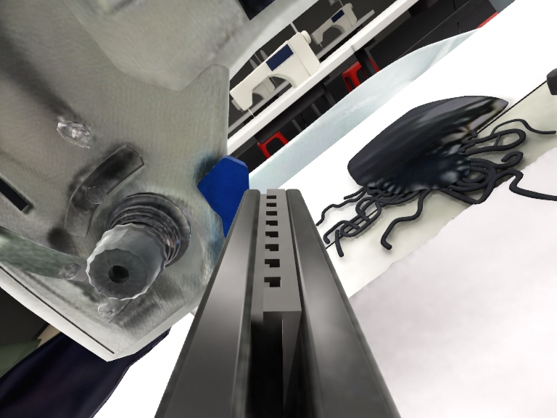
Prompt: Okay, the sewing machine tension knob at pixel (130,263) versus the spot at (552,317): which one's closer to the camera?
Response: the sewing machine tension knob at pixel (130,263)

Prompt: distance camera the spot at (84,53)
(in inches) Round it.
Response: about 3 inches

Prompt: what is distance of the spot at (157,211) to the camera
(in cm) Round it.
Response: about 9 centimeters

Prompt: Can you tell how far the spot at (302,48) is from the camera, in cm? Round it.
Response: about 172 centimeters

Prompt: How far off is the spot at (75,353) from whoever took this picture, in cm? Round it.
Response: about 41 centimeters

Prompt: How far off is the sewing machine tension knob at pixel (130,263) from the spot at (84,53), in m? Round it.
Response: about 0.06 meters

